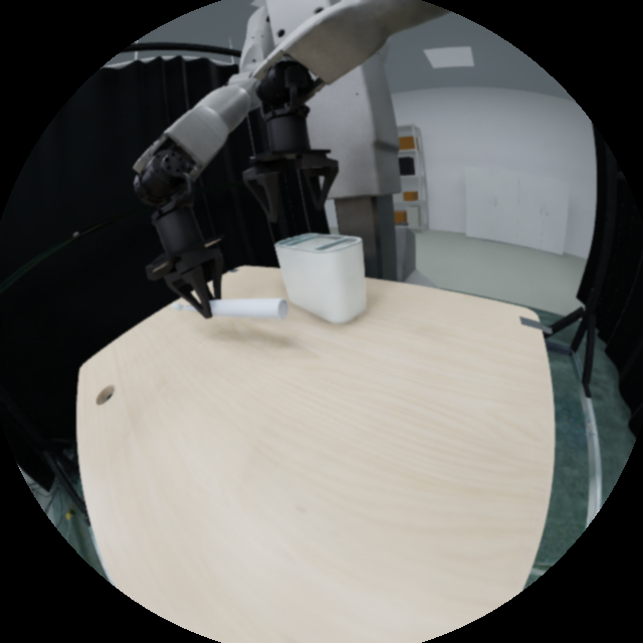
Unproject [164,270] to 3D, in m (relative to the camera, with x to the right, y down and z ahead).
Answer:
(-0.256, -0.083, 0.311)

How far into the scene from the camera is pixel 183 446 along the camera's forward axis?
188 mm

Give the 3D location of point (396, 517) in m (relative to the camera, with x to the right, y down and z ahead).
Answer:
(0.053, 0.139, 0.116)

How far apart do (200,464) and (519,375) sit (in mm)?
349

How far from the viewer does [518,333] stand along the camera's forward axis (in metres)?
0.244

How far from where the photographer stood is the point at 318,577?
8.5 cm

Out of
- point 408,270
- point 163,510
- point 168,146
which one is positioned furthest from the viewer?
point 408,270

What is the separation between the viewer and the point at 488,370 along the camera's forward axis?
210 mm

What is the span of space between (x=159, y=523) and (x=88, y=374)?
17.14 inches

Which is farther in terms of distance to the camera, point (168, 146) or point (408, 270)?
point (408, 270)

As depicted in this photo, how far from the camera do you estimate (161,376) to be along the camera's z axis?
0.960 ft

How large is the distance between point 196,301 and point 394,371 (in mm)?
274

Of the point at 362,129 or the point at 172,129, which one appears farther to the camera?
the point at 362,129

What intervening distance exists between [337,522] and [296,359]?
19.7 cm

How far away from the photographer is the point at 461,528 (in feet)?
0.307

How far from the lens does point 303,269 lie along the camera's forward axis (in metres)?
0.322

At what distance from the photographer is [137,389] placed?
0.889ft

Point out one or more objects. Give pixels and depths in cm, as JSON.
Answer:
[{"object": "toothbrush holder", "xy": [344, 296], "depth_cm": 30.9}, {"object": "white toothbrush", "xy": [234, 309], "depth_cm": 27.9}]
